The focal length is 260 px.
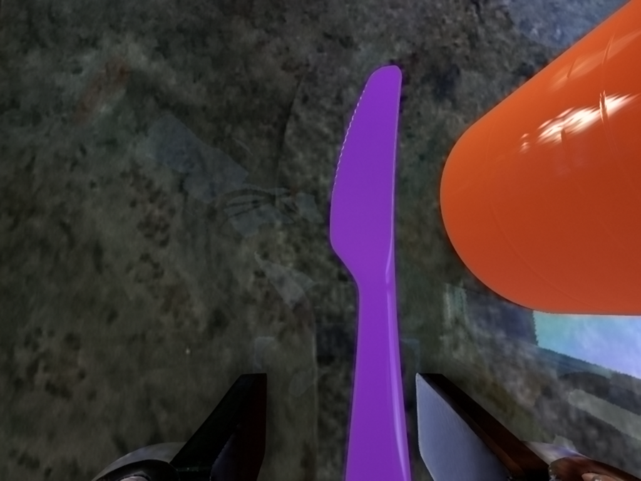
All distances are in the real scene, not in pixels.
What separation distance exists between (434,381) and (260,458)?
4.9 cm

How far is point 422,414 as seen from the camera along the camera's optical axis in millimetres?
69

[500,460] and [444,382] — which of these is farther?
[444,382]

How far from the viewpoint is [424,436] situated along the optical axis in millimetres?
67

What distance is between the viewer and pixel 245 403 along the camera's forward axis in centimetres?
5.6

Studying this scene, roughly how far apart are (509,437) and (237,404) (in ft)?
0.171

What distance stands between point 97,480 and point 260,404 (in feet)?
0.122

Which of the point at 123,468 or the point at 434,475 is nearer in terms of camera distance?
the point at 123,468

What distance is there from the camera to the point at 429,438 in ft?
0.211

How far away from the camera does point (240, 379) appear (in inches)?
2.69

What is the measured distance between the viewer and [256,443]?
0.061 metres

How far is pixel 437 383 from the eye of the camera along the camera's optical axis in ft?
0.213

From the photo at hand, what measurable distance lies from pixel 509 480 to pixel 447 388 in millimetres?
25

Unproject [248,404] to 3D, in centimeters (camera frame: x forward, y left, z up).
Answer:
(5.5, 1.6, -3.5)

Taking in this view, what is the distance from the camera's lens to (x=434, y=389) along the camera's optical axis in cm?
6.1

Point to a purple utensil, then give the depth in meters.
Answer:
(357, 218), 0.087 meters

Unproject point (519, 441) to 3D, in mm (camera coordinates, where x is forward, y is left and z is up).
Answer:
(44, -34, -34)
